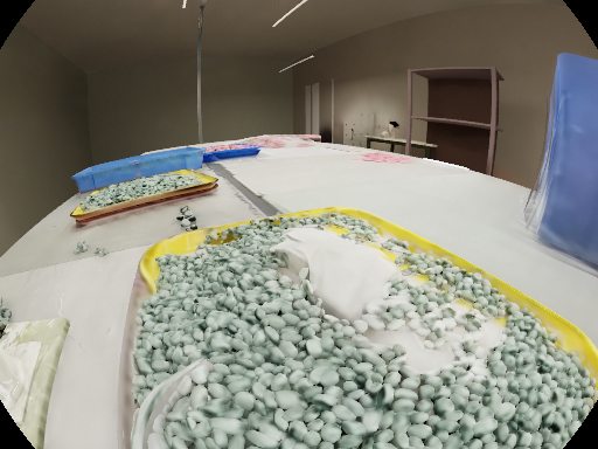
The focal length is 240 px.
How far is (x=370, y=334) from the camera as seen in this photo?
0.340 feet

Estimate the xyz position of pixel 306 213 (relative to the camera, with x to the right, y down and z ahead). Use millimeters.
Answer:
(7, -11, 233)

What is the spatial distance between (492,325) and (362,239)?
0.415 feet

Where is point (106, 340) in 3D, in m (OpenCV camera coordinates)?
(-0.104, 0.063, 0.089)

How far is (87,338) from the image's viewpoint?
0.09m

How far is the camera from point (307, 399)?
6.5 centimetres

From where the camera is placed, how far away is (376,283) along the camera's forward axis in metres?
0.13

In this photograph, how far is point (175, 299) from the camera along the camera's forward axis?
0.12 meters

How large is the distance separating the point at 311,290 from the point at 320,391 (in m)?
0.06

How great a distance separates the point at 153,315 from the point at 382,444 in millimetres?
118

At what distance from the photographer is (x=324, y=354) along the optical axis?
3.39 inches

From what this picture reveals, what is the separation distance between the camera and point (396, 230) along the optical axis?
0.642 feet

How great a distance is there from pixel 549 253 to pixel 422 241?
0.604ft

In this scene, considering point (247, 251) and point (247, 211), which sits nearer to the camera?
point (247, 251)

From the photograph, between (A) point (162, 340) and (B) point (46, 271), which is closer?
(A) point (162, 340)

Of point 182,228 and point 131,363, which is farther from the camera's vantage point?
point 182,228

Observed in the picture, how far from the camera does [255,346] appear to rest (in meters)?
0.09

